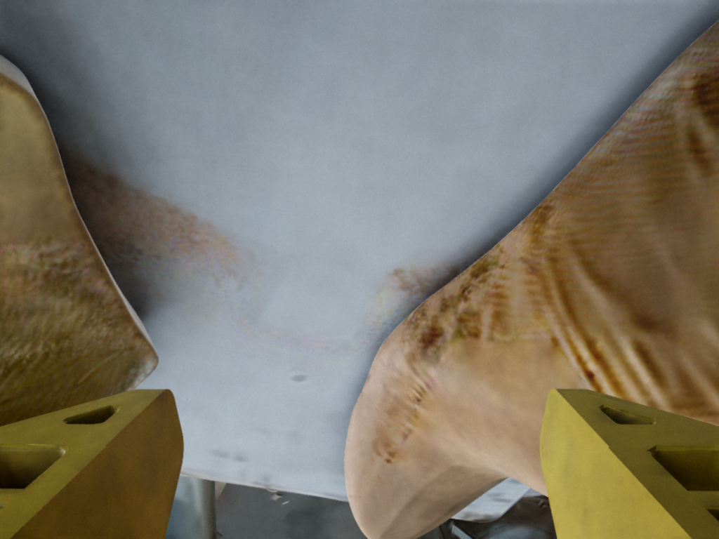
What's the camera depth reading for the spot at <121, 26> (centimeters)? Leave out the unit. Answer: 14.7
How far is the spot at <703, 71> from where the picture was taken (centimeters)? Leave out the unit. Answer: 14.3
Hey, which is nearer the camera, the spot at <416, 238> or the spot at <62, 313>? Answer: spot at <62, 313>
